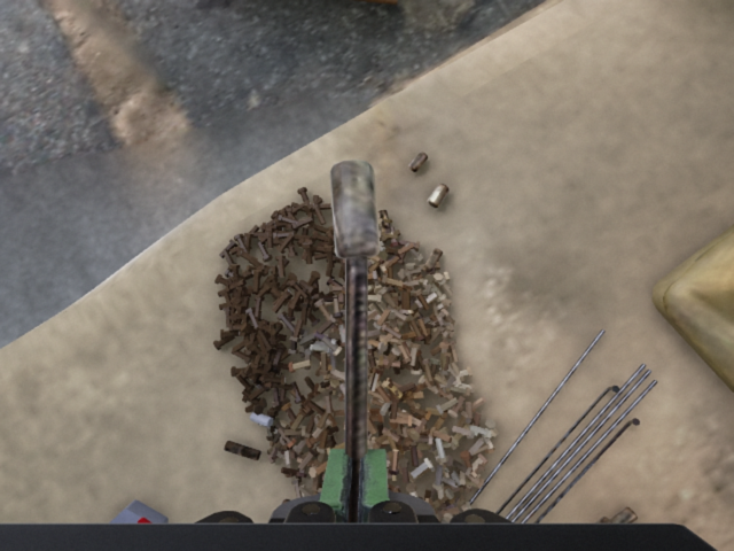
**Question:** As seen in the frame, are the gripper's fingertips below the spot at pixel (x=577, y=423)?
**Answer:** Yes.

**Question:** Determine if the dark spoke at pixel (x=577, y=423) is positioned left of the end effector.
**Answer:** No.

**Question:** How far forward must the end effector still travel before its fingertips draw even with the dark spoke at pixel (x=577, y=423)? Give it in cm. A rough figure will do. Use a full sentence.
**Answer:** For the fingertips to be even with the dark spoke at pixel (x=577, y=423), the arm must advance 9 centimeters.

